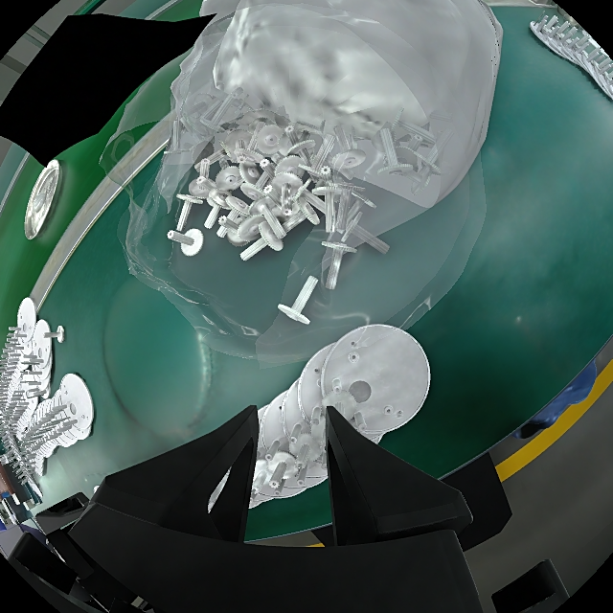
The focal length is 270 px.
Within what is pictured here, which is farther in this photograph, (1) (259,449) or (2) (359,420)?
(1) (259,449)

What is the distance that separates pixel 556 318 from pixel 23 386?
2.157 feet

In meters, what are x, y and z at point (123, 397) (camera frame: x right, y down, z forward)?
(-0.171, 0.085, 0.203)

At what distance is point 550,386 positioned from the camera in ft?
0.426

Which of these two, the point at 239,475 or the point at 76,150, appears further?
the point at 76,150

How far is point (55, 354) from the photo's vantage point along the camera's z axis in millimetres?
235

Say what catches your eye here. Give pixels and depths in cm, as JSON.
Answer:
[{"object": "metal rail", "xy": [67, 248], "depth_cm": 22.7}]

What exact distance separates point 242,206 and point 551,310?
22.1 cm

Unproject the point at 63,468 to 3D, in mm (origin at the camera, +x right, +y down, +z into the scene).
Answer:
(-378, 253, 244)

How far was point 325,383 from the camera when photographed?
0.501 feet

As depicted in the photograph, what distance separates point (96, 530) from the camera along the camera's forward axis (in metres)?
0.026

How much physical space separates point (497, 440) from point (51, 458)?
59.1 centimetres

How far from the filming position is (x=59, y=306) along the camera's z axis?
23.1 cm

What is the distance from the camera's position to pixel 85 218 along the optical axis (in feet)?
0.719

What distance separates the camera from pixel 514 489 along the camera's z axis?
28.53 inches

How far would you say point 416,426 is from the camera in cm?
15.1

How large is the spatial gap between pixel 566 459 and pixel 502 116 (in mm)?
1420

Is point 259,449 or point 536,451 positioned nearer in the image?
point 259,449
